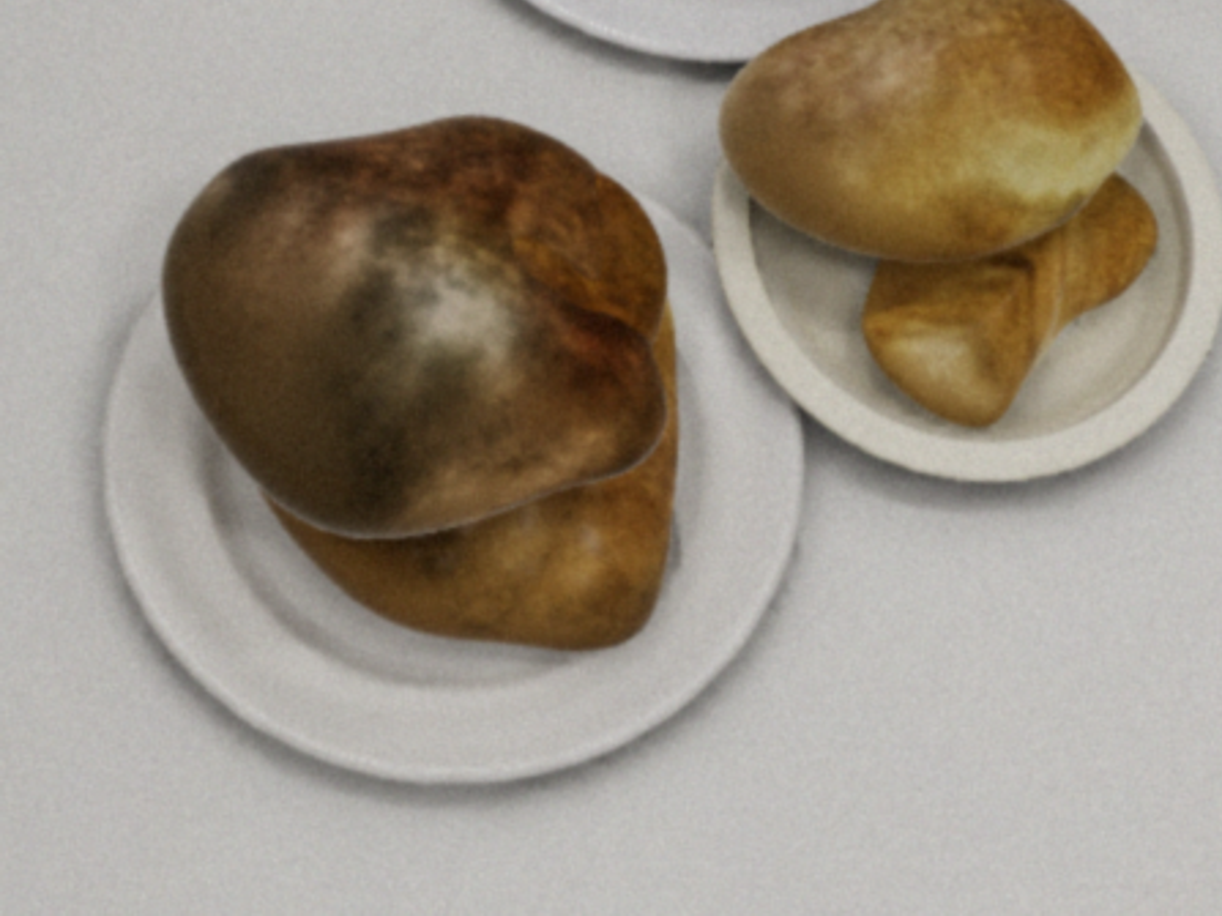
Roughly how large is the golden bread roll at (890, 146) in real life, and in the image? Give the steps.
Actual span ≈ 10.3 cm
Edges: (762, 207), (1107, 43)
Span in pixels = √((1107 − 762)² + (207 − 43)²) = 382 px
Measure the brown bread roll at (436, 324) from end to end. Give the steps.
Actual span ≈ 12.6 cm
Edges: (177, 368), (666, 286)
Span in pixels = √((666 − 177)² + (368 − 286)²) = 496 px
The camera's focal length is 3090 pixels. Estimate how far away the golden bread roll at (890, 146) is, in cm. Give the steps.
Distance = focal length × actual span ÷ span in pixels = 3090 × 10.3 ÷ 382 = 83.3 cm
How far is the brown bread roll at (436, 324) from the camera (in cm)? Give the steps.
Distance = focal length × actual span ÷ span in pixels = 3090 × 12.6 ÷ 496 = 78.5 cm
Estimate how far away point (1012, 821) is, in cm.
81.7
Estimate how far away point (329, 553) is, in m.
0.804
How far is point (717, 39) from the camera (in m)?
0.896
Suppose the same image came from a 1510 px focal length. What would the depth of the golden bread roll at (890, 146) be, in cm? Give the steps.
Distance = focal length × actual span ÷ span in pixels = 1510 × 10.3 ÷ 382 = 40.7 cm
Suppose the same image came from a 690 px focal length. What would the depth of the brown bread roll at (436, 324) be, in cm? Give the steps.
Distance = focal length × actual span ÷ span in pixels = 690 × 12.6 ÷ 496 = 17.5 cm
